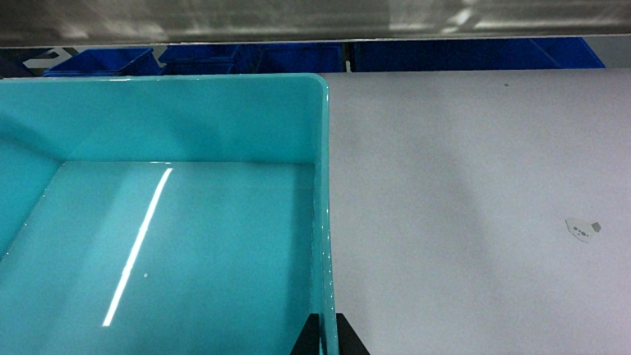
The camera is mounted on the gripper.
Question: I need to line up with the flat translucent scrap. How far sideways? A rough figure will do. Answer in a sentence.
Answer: For the fingers to line up with the flat translucent scrap, the hand should shift 12 in to the right.

